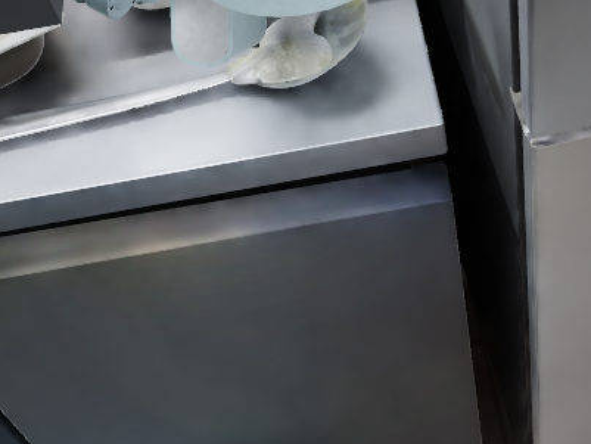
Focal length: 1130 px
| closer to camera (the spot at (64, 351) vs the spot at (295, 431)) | spot at (64, 351) |
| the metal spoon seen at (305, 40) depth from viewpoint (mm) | 947 |
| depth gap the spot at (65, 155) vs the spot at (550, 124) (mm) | 166 |
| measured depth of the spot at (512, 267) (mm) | 1118 |
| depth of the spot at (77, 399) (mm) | 1184 |
